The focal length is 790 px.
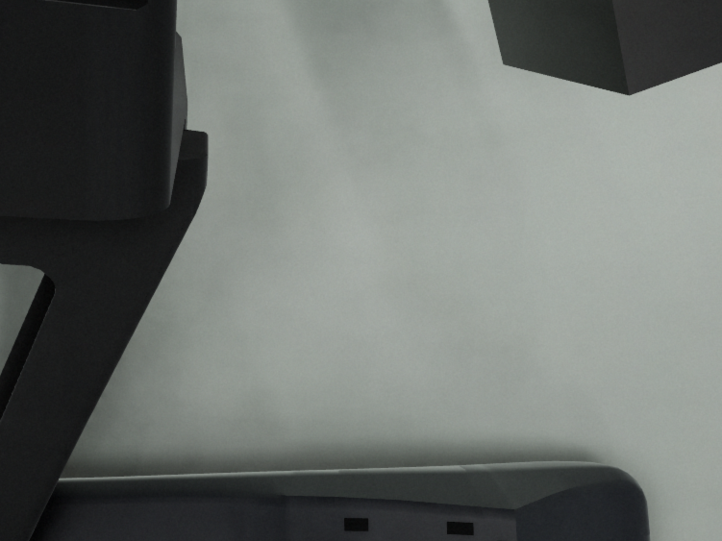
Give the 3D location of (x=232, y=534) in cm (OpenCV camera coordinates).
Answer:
(-2.0, 4.2, 12.5)

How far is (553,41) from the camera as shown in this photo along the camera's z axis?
106 millimetres

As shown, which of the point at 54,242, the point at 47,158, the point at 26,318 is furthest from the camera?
the point at 26,318

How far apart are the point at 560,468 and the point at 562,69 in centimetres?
7.6

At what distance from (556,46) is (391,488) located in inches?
2.89

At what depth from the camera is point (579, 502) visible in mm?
139

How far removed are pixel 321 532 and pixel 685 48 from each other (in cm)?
8.7

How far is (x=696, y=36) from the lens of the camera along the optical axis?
0.09 metres

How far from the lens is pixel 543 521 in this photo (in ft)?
0.43

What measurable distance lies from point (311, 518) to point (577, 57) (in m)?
0.08

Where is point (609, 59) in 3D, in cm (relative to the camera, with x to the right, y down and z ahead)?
(2.9, -2.5, 9.2)

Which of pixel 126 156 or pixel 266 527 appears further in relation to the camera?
pixel 266 527

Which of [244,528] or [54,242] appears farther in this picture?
[244,528]

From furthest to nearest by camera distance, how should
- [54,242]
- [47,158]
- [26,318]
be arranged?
[26,318], [54,242], [47,158]

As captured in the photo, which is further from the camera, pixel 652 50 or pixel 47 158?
pixel 652 50

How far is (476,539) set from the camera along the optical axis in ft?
0.41

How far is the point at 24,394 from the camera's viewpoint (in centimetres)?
9.8

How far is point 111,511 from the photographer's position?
12.5 cm

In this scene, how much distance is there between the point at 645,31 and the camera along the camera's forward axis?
0.09 meters

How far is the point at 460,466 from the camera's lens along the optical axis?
0.14 m

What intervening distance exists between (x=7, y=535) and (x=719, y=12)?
0.11 metres

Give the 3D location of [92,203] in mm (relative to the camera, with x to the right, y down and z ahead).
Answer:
(-18, -5, 55)
